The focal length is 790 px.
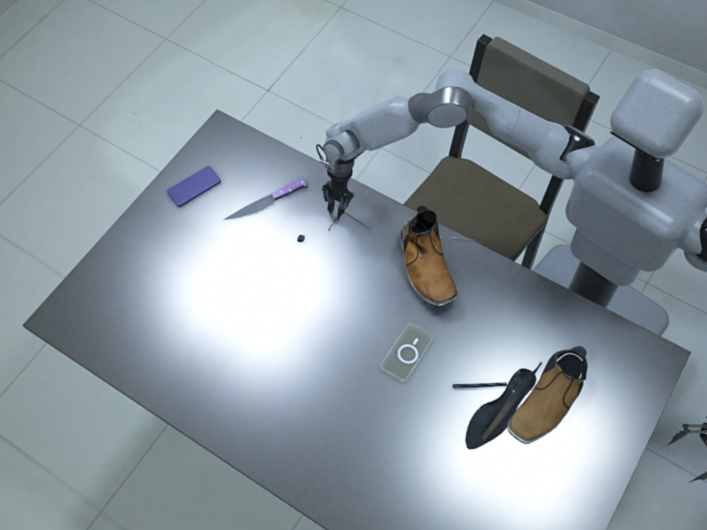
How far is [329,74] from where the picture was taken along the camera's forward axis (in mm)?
3613

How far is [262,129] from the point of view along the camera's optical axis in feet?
11.414

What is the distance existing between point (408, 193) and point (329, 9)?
3.681 feet

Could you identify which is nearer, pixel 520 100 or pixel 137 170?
pixel 520 100

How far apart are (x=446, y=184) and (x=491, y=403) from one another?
94.6 cm

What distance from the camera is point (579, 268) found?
229.2 cm

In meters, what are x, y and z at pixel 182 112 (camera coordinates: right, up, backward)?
(-0.767, 0.686, -3.543)

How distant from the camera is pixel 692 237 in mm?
1835

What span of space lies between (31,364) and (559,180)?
6.710 feet

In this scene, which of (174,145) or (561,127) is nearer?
(561,127)

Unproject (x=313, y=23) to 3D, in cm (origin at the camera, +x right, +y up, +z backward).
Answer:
(-19.3, 115.8, -377.0)

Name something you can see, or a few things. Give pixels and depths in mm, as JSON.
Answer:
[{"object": "brown boot", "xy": [420, 268], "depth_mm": 2171}, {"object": "dark insole", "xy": [475, 437], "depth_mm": 2008}, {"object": "long flat strip", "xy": [527, 379], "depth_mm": 2073}, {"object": "phone case", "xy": [411, 334], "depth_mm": 2152}, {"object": "brown shoe", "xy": [567, 379], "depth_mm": 1953}, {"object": "purple phone", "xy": [201, 183], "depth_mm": 2408}]

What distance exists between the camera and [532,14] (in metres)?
3.719

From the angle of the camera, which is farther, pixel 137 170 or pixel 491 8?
pixel 491 8

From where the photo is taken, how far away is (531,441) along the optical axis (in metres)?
1.954

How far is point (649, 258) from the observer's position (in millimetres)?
1920

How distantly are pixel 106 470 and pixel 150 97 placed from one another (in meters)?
1.692

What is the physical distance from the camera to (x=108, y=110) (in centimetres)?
356.4
